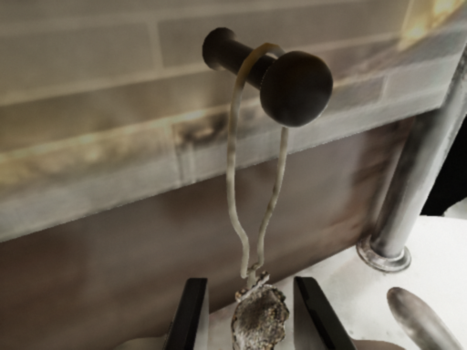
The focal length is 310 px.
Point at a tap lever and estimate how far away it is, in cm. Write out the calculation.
Position in the image: (438, 333)
Endpoints: (406, 336), (435, 312)
Size in the image = √((435 − 406)² + (336 − 312)²) = 38 px
Real size ≈ 2.1 cm
Depth = focal length × real size ÷ size in the image = 310 × 2.1 ÷ 38 = 17.1 cm
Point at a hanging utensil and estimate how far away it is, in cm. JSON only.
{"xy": [252, 328], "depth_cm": 15.8}
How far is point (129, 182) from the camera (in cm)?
11.4
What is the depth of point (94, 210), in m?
0.114
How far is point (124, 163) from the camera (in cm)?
11.0
